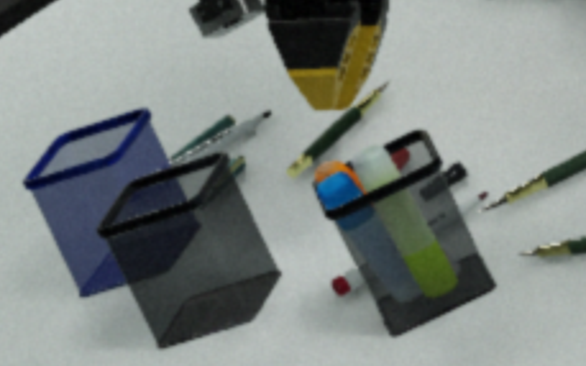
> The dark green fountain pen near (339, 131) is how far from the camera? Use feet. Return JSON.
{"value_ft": 12.7}
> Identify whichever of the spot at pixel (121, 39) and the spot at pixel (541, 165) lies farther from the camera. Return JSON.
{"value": "spot at pixel (121, 39)"}
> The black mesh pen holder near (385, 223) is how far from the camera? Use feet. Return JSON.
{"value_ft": 11.3}
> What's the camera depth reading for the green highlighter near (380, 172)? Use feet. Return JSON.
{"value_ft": 11.2}
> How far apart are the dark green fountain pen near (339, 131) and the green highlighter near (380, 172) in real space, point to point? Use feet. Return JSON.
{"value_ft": 1.5}
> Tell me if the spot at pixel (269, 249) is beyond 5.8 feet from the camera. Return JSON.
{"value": true}
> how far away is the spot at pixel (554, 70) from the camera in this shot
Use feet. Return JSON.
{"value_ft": 12.5}
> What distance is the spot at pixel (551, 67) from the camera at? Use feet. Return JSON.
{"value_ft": 12.5}
